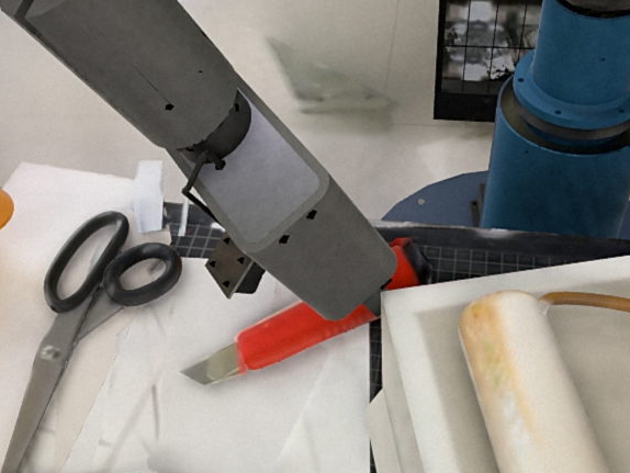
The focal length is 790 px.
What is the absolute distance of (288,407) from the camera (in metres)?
0.45

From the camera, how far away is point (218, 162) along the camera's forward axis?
33.4 centimetres

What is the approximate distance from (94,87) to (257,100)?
0.254 ft

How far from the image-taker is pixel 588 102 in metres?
0.78

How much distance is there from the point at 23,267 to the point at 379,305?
9.97 inches

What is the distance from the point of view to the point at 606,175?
0.82 metres

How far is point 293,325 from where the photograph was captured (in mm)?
472

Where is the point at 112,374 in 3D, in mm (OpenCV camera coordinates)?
(-123, 84, 477)

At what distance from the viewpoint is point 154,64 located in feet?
0.93

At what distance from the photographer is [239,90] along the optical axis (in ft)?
1.15

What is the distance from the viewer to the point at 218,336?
0.49 metres

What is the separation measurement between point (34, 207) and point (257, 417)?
0.809 ft

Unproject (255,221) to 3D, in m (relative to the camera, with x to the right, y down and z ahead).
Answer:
(-0.024, -0.006, 0.316)
